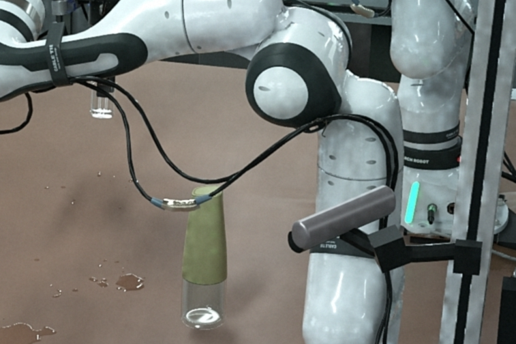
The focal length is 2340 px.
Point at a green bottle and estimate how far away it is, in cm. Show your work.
Pixel: (210, 237)
Opposite edges: (182, 259), (226, 260)
Apparent span = sqrt((226 - 182)^2 + (260 - 259)^2) = 44 px
True span ≈ 7.0 cm
Depth = focal length * true span / apparent span = 2340 * 7.0 / 44 = 372.3 cm
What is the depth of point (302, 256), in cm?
401.1
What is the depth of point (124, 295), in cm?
385.9
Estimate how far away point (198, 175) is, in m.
4.319
